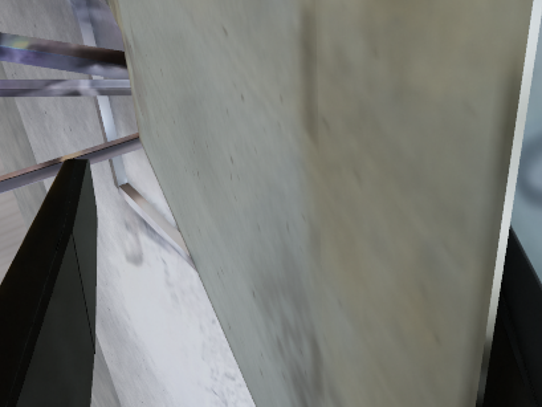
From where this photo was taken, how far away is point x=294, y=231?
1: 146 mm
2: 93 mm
1
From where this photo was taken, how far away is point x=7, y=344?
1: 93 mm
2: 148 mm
1
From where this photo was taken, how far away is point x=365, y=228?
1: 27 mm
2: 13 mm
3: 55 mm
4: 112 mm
4
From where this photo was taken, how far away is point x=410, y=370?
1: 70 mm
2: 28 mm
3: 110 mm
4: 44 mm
3
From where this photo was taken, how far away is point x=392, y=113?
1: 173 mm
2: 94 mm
2
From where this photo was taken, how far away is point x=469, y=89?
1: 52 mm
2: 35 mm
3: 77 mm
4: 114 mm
3
